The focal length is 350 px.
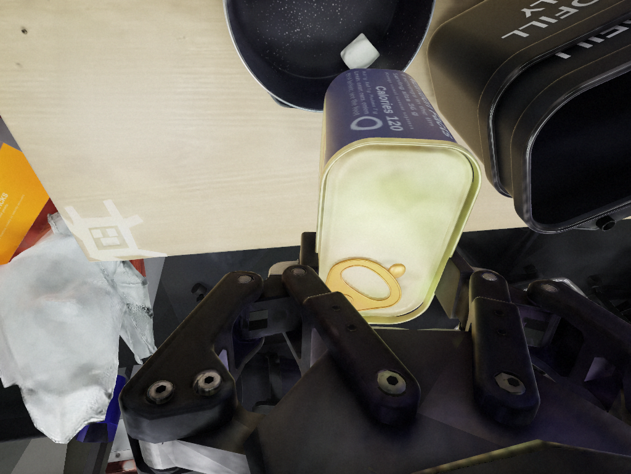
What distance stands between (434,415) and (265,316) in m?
0.062

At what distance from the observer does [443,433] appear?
0.069 metres

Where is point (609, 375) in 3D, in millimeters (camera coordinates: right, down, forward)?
(90, 42, 106)

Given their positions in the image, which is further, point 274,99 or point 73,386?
point 73,386

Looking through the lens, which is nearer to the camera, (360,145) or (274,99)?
(360,145)

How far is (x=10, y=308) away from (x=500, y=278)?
2.460 ft

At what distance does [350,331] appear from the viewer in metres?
0.087

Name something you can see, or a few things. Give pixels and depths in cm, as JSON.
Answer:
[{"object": "white marshmallow", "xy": [364, 52], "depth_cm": 33.7}, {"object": "rounded rectangular can", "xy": [403, 241], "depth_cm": 14.2}]

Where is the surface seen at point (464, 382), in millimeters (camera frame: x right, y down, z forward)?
(35, 34, 81)

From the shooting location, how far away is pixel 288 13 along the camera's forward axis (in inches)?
12.88

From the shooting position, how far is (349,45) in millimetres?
343

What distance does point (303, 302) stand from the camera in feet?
0.343

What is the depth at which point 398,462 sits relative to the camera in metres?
0.063

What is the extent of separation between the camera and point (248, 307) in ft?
0.375

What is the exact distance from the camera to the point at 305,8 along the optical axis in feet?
1.072

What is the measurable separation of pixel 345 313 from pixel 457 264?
6.6 cm

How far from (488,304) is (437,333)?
0.69 inches

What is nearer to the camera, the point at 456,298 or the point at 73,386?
the point at 456,298
